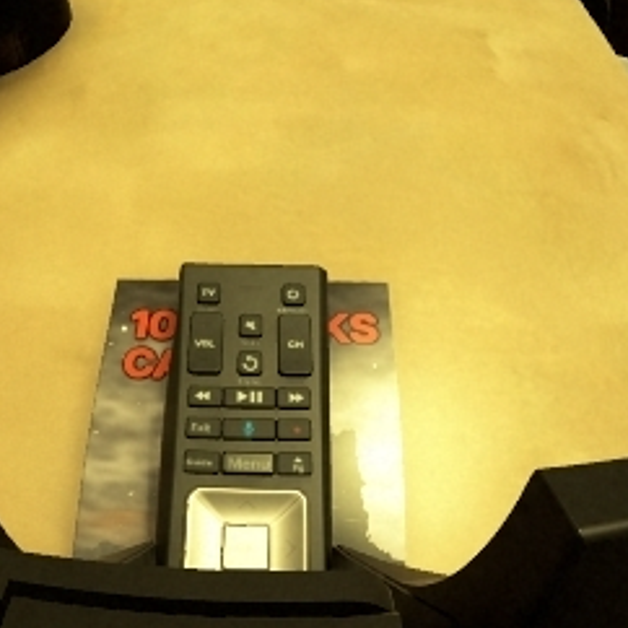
**Question:** how far away is the black remote control near x=221, y=387 from point x=273, y=471
Answer in a sentence.
**Answer:** Point x=273, y=471 and the black remote control near x=221, y=387 are 29 millimeters apart.

**Question:** Looking at this photo, what's the depth of the black remote control near x=221, y=387? Answer in a sentence.
**Answer:** In camera coordinates, the black remote control near x=221, y=387 has a depth of 167 millimeters.

**Question:** I want the one farther from the camera, point x=154, y=489 or point x=229, y=528. Answer in a sentence.
**Answer:** Depth comparison of point x=154, y=489 and point x=229, y=528: the farther is point x=154, y=489.

**Question:** Find the distance between point x=35, y=141 and the camera. Answer in a sentence.
**Answer:** The camera is separated from point x=35, y=141 by 288 millimeters.

**Question:** Let me know the depth of point x=53, y=79. Answer in a sentence.
**Answer:** The photo places point x=53, y=79 at a depth of 317 millimeters.

**Question:** how far away is point x=110, y=154 from point x=53, y=79
Answer in a sentence.
**Answer:** The straight-line distance between point x=53, y=79 and point x=110, y=154 is 87 millimeters.

**Question:** Work out which of point x=110, y=154 and point x=273, y=471 is closer to the camera. Answer in a sentence.
**Answer:** Of point x=110, y=154 and point x=273, y=471, the shallower in depth is point x=273, y=471.

